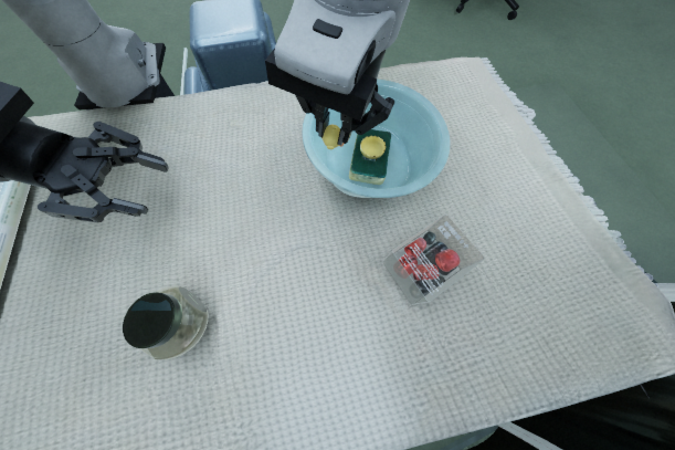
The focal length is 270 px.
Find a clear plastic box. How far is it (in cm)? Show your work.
Position in the image: (415, 263)
Edges: (398, 285), (464, 234)
Apparent size = √((464 - 398)² + (285 - 234)²) = 83 px
Real size ≈ 12.8 cm
Distance from the camera = focal length × real size / apparent size = 270 × 12.8 / 83 = 41.6 cm
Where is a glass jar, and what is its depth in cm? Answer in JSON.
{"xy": [190, 313], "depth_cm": 36.5}
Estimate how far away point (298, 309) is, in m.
0.432
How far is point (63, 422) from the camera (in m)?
0.370
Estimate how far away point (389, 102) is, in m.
0.309
